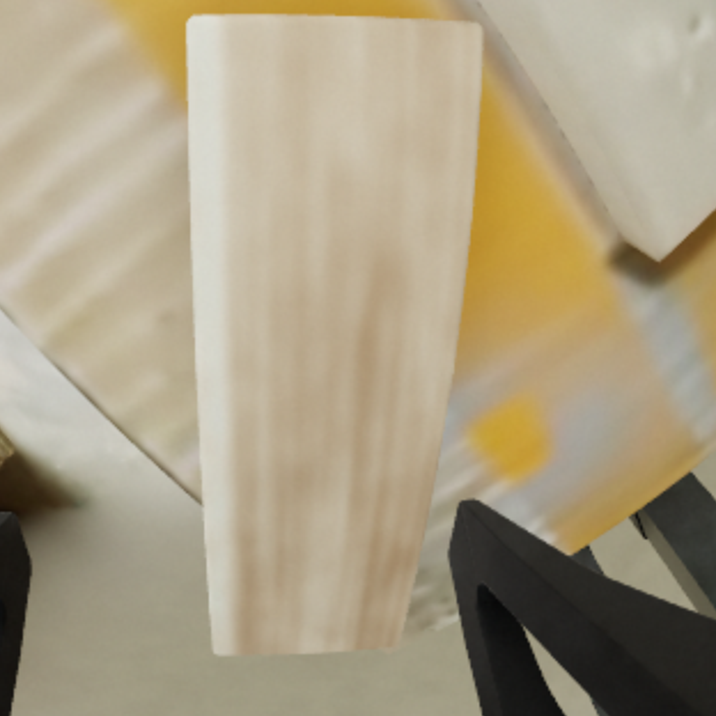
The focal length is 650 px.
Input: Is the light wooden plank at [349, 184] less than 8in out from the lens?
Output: Yes
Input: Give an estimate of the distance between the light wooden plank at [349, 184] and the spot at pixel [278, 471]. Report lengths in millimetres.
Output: Estimated: 58mm.
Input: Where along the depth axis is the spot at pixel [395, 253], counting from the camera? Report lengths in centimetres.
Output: It's roughly 11cm from the lens.
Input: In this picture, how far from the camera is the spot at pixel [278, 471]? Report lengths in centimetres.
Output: Close to 13cm.
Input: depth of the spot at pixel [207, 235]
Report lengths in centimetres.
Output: Maybe 10cm.
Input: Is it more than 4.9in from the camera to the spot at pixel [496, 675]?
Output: No
